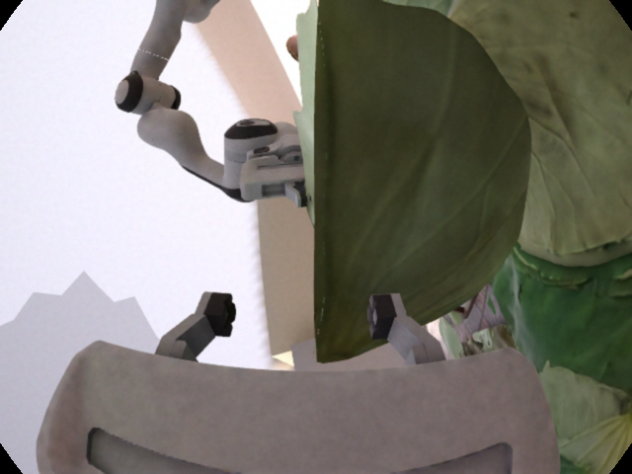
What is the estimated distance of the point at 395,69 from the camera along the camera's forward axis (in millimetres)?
116

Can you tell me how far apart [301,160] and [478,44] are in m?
0.365

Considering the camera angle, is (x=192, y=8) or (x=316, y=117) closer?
(x=316, y=117)

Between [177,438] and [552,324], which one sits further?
[552,324]

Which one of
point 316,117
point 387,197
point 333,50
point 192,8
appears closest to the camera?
point 333,50

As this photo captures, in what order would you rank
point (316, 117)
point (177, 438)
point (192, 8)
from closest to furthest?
point (177, 438) < point (316, 117) < point (192, 8)

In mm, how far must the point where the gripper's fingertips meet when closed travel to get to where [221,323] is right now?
42

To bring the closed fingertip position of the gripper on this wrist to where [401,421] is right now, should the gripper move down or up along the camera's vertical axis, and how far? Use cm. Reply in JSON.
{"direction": "down", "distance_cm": 2.4}

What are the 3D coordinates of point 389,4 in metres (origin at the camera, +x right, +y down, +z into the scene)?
(0.038, -0.122, 0.093)

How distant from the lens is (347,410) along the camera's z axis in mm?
68

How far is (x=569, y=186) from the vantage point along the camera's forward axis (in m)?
0.195

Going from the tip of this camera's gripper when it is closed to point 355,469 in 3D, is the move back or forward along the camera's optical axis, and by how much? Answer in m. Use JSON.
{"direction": "back", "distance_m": 0.080}

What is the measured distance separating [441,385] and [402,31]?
0.164 meters

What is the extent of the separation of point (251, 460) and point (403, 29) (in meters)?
0.193

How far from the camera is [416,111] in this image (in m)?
0.128

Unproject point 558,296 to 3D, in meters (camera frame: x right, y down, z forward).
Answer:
(0.351, 0.087, 0.253)

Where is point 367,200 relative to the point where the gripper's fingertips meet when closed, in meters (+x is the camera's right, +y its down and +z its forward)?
(0.040, -0.056, 0.026)

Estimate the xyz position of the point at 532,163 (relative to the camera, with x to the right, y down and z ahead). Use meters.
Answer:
(0.282, -0.096, 0.245)

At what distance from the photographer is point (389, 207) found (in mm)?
160

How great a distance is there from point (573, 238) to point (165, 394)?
0.391m

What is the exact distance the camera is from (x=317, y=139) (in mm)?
141

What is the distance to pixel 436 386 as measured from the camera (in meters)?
0.072

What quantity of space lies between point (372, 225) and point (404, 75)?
96mm

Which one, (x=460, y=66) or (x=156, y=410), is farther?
(x=460, y=66)

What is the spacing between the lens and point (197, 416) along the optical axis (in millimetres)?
63

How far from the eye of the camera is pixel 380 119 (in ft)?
0.434

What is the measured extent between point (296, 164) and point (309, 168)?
86 mm
